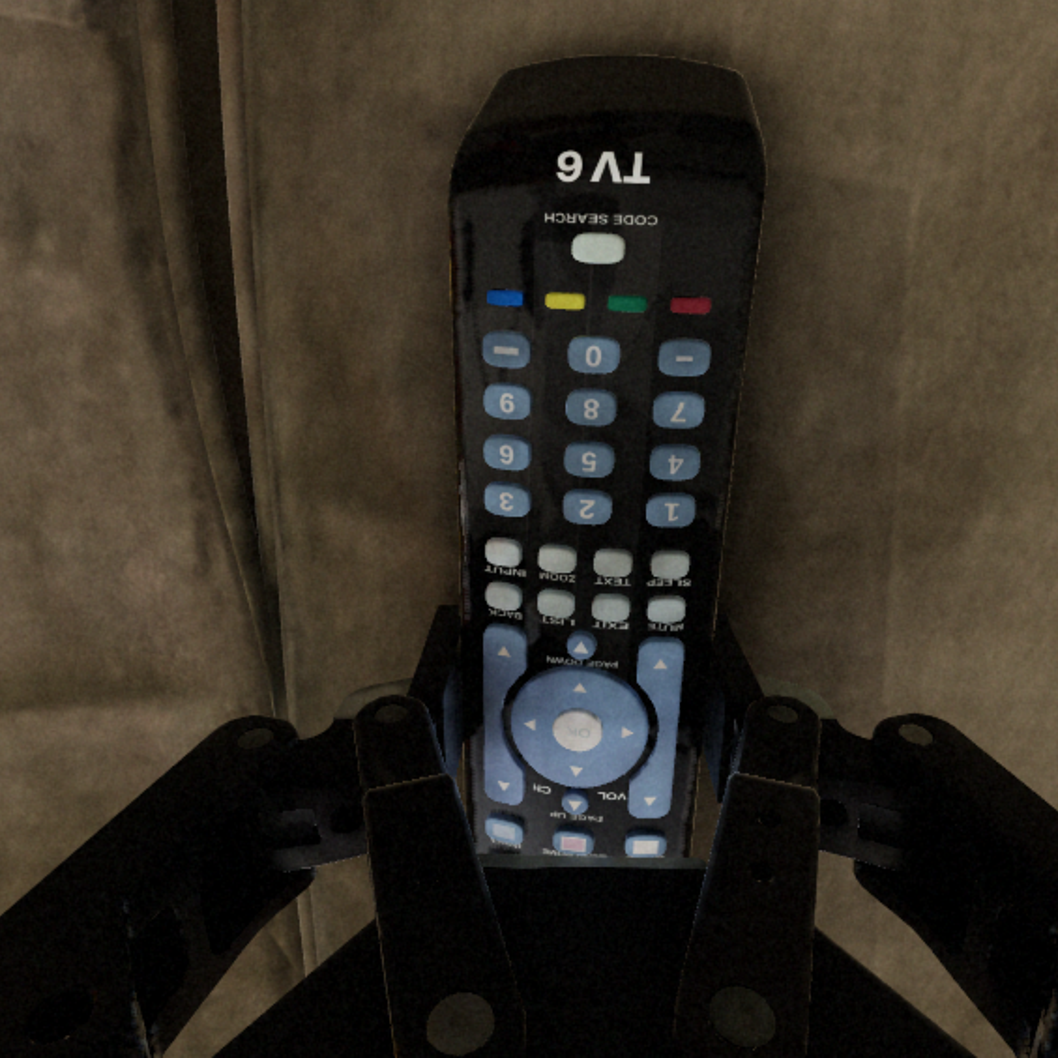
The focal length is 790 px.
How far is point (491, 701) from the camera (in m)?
0.148
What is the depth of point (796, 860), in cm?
8.8
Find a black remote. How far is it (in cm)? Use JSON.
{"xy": [613, 251], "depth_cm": 11.8}
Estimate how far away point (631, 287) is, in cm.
12.1
